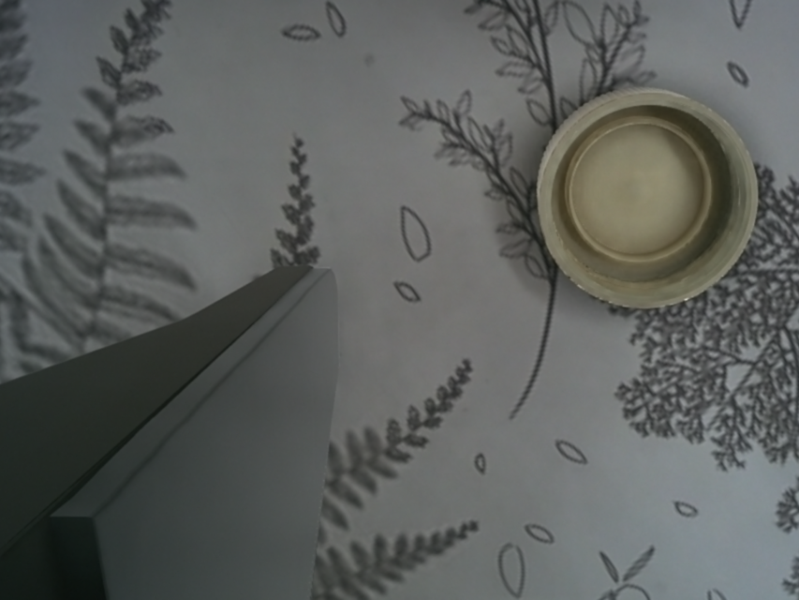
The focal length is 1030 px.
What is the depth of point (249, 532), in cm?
7.9
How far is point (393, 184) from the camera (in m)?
0.16
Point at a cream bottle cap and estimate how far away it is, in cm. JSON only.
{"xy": [607, 187], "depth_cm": 15.6}
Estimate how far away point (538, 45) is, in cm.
15.2
